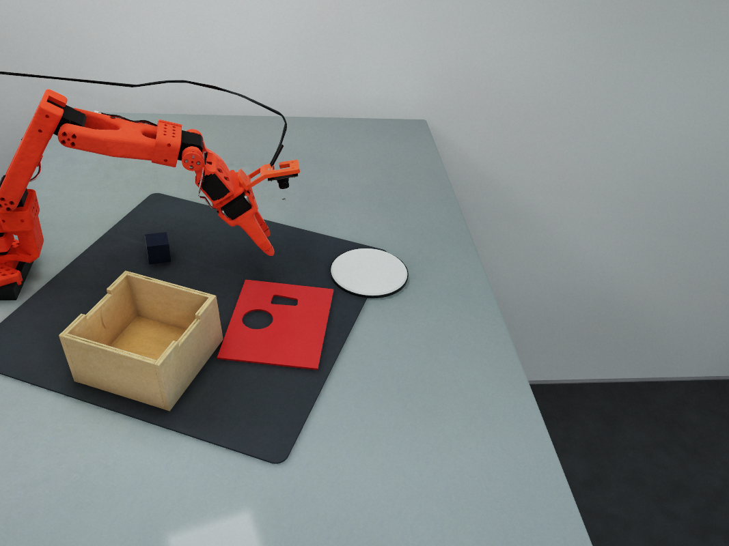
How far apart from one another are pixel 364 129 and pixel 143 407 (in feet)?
2.462

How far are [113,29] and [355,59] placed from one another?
1.394 ft

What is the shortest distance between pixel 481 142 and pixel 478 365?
70.7cm

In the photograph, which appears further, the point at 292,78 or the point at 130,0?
the point at 292,78

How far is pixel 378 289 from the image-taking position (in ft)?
3.175

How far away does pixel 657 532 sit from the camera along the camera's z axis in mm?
1574

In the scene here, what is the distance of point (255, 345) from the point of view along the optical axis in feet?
2.853

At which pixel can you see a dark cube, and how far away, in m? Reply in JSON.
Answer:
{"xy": [154, 254], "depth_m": 0.979}

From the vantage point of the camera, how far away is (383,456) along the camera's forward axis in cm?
75.9

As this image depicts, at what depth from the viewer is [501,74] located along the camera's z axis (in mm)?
1381

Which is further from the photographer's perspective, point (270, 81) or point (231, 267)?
point (270, 81)

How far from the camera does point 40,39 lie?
4.154 ft

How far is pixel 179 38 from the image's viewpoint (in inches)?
50.61

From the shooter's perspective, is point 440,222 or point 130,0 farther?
point 130,0

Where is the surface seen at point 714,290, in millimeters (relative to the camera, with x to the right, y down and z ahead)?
(872, 43, 1781)

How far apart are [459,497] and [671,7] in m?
1.053

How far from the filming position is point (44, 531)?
26.28 inches

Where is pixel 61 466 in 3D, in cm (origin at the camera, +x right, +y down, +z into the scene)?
(-30.0, 19.2, 72.4)

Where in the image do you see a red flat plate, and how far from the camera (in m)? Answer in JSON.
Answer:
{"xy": [297, 324], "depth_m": 0.905}

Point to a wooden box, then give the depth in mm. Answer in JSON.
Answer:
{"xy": [175, 325], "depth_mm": 882}
